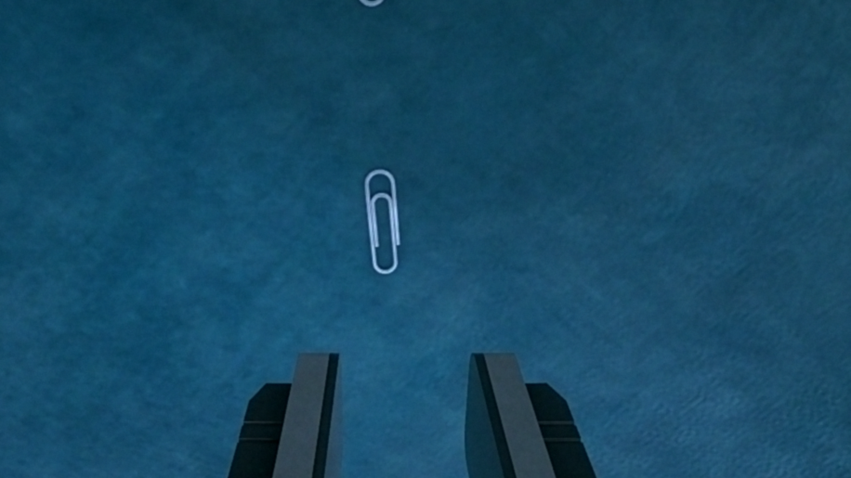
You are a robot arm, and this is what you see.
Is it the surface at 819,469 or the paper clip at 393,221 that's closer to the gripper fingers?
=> The nearer one: the paper clip at 393,221.
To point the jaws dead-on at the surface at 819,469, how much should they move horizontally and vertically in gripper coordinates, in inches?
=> To center the surface at 819,469 on the tool axis, the gripper moves 5.2 in to the right and 3.2 in down.
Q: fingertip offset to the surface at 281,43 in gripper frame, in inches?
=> Move 1.0 in to the left, 1.7 in up and 3.3 in forward.
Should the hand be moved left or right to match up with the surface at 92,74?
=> Confirmed: left.
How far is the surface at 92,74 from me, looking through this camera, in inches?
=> Roughly 7.3 in from the viewpoint.
